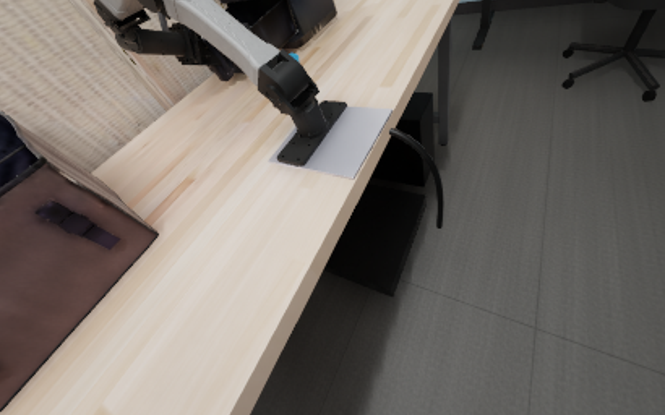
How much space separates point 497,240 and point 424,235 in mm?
305

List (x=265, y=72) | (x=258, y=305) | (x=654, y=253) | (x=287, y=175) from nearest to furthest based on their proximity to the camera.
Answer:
1. (x=258, y=305)
2. (x=265, y=72)
3. (x=287, y=175)
4. (x=654, y=253)

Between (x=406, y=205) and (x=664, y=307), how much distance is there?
0.925m

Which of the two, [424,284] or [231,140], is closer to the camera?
[231,140]

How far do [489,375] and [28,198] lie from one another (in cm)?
116.7

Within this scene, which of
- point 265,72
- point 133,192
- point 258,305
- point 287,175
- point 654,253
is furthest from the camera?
point 654,253

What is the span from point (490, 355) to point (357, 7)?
1380mm

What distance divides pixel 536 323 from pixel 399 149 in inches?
33.38

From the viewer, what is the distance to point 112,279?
0.494 m

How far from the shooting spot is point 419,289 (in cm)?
106.9

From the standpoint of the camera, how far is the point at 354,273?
111.0cm

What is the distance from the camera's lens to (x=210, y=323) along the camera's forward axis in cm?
39.5

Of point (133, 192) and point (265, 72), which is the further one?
point (133, 192)

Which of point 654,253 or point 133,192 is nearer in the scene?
point 133,192

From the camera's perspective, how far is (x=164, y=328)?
1.364 feet

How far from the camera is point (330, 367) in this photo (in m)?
1.027

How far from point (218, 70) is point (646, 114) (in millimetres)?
1982

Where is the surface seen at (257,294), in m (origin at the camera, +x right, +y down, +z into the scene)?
(-0.103, 0.121, 0.397)

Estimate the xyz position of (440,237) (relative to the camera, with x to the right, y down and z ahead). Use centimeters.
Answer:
(50.3, 13.1, 116.2)

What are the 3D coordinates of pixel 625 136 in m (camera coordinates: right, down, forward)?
(1.446, -0.351, 1.125)

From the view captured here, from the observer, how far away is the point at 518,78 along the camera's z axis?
1.594 m

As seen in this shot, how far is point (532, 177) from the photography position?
117.1cm

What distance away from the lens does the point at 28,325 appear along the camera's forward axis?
1.388ft
